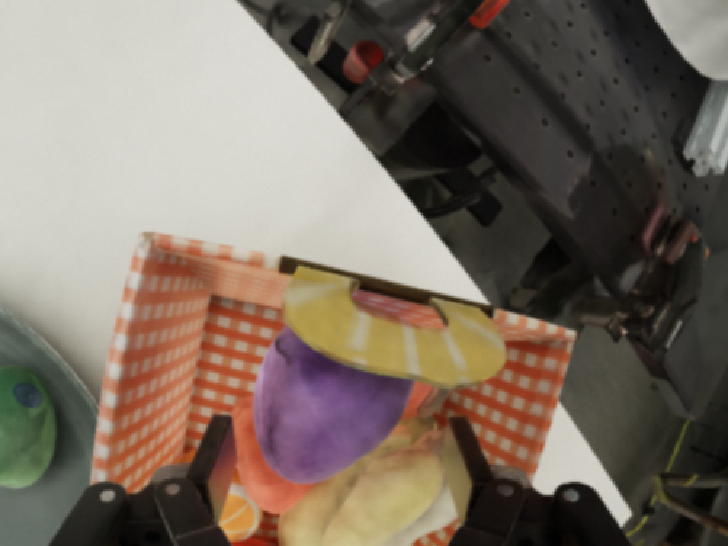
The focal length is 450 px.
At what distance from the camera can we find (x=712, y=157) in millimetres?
251

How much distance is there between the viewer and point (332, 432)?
0.470 ft

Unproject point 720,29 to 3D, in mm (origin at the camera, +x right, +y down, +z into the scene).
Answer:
(218, -143, 185)

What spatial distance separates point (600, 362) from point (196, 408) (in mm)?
1364

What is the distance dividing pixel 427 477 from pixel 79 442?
7.64 inches

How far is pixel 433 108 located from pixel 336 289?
330 millimetres

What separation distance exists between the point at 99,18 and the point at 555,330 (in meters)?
0.294

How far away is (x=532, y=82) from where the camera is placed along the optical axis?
0.780 feet

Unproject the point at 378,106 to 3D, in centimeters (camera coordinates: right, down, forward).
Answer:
(0.9, -9.6, 24.9)

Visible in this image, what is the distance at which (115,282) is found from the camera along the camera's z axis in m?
0.220

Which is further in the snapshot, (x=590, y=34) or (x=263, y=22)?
(x=263, y=22)

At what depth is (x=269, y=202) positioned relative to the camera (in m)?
0.241

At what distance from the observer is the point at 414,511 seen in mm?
174

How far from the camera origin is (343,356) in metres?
0.121

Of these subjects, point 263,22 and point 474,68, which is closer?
point 474,68

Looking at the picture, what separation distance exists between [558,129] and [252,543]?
0.965 feet

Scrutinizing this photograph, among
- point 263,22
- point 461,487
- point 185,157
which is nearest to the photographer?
point 461,487

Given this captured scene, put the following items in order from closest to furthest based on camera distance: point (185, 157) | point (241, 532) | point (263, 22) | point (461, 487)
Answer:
point (461, 487), point (241, 532), point (185, 157), point (263, 22)

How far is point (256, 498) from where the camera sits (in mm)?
184

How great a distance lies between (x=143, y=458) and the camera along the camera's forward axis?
0.543 feet

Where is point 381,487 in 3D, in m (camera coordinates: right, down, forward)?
(0.008, 0.089, 0.173)

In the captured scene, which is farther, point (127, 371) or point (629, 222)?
point (629, 222)

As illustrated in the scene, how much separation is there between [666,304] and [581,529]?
0.643 feet
